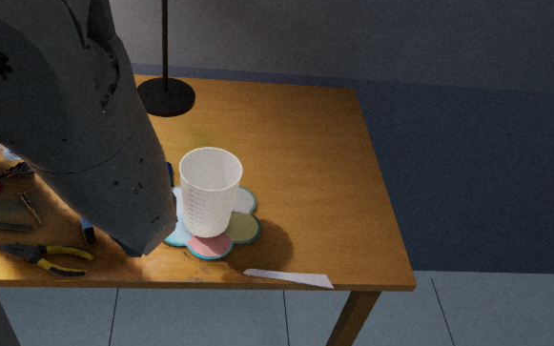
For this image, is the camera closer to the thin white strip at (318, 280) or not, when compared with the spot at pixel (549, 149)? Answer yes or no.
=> yes
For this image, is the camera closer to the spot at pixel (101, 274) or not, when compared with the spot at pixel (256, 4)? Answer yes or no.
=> yes
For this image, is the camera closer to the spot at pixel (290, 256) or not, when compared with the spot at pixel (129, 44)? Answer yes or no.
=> yes
